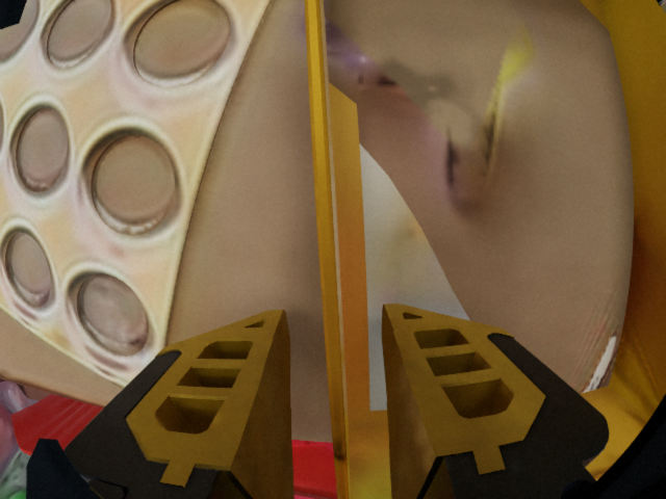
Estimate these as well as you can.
Camera-to-spot at x=380, y=417 range (metres)?
0.115 metres
What distance separates the spot at x=457, y=258 from the camera (metres)?
0.105 metres
The cream insert tray at x=98, y=81 further away than the spot at x=237, y=474? (yes/no)
yes
Which is farther from the spot the photo was taken from, the spot at x=4, y=359 or the spot at x=621, y=359?
the spot at x=4, y=359
Camera distance of the spot at x=620, y=399 (metres)?
0.099 metres
Camera distance of the spot at x=91, y=108 (metres)?
0.098 metres
